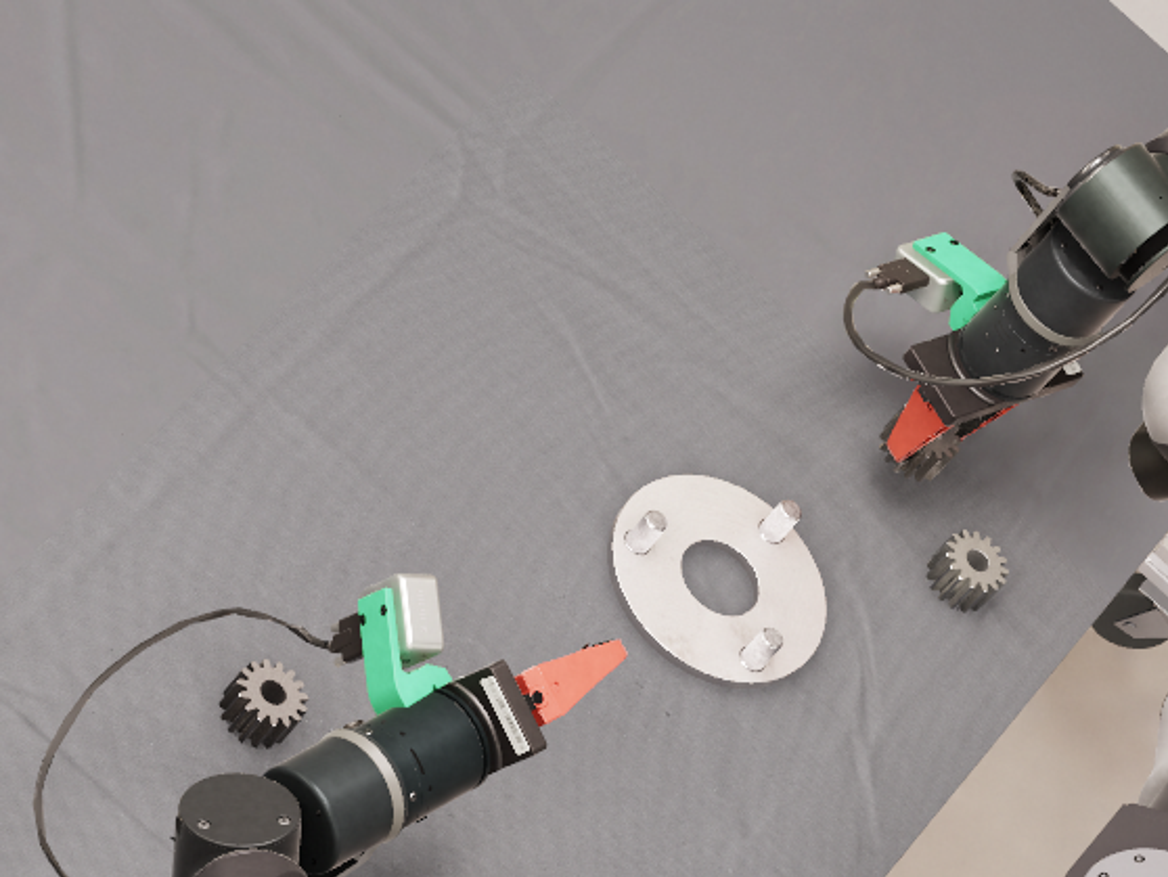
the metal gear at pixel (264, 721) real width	0.04 meters
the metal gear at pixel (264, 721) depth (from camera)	3.44 meters
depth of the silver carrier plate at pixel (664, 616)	3.63 meters
